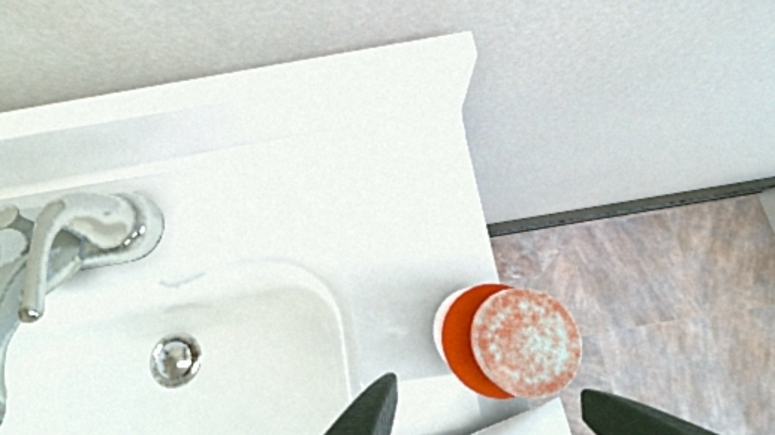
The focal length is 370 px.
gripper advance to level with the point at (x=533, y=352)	3.6 cm
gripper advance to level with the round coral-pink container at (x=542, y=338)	3.8 cm
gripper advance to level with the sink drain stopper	23.6 cm
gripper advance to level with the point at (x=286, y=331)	24.1 cm
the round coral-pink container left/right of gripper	Right
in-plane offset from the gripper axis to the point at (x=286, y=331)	Left by 15.4 cm; down by 5.6 cm
